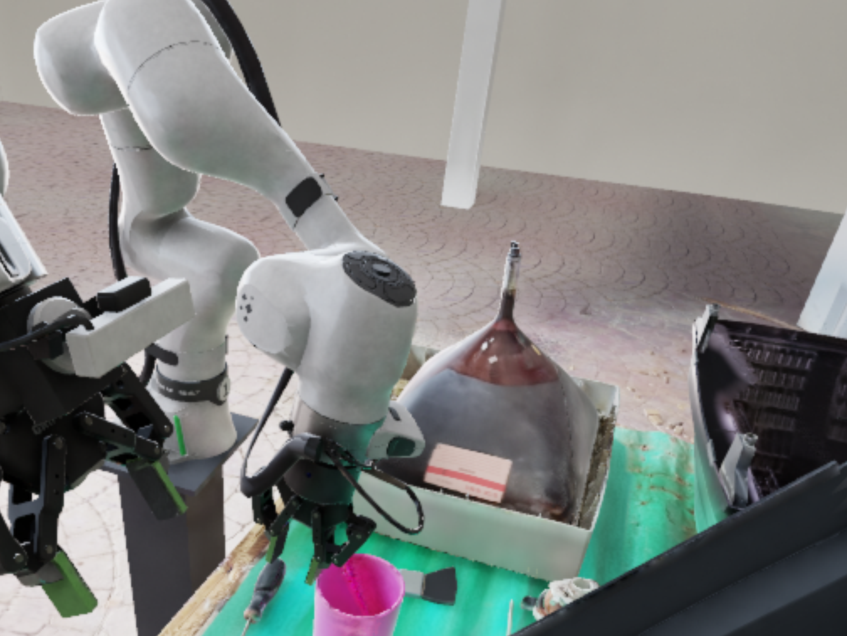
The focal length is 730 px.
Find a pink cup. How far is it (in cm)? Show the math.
Pixel: (345, 616)
Opposite edges: (314, 612), (393, 633)
Apparent size = √((393 − 314)² + (633 − 612)²) = 82 px
Real size ≈ 9.3 cm
Depth = focal length × real size / apparent size = 730 × 9.3 / 82 = 82.8 cm
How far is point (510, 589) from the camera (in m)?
1.04
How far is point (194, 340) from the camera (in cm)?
112.9
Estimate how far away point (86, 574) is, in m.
2.10
